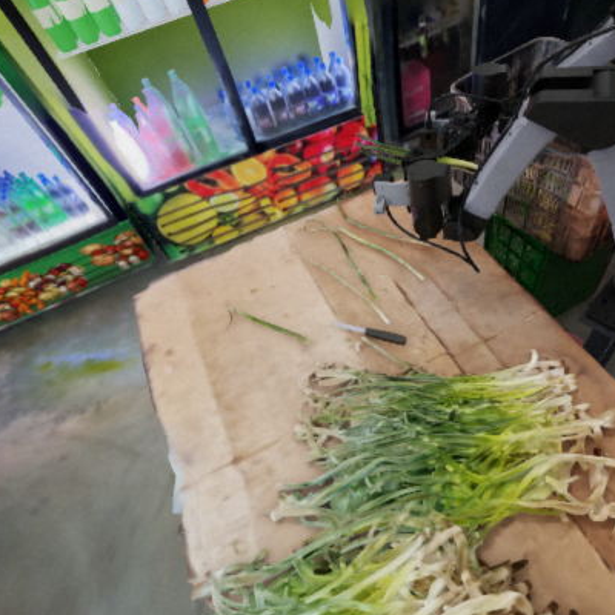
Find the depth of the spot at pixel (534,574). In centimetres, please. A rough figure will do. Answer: approx. 53 cm
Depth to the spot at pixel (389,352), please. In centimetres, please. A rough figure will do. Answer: approx. 83 cm
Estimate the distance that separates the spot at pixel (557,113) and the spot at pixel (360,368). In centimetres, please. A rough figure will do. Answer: approx. 53 cm
